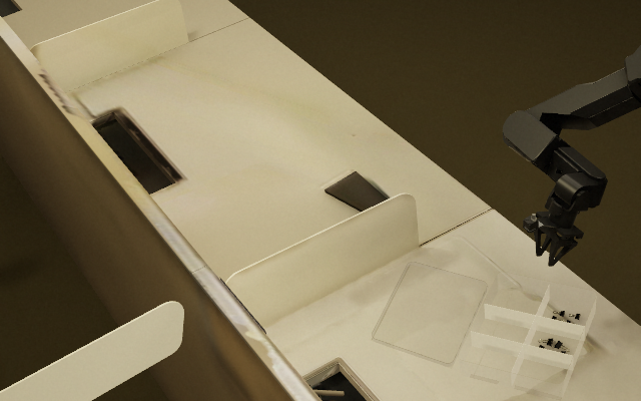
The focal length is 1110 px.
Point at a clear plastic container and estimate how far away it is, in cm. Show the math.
Location: (435, 310)
Opposite edges: (389, 297), (581, 347)
Span in the image = √((581 - 389)² + (347 - 297)²) = 198 px
Real span ≈ 47.2 cm
Depth = focal length · real span / span in the image = 1110 · 47.2 / 198 = 264.6 cm
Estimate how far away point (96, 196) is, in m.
3.234
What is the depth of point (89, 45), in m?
3.676
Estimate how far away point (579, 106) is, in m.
2.567
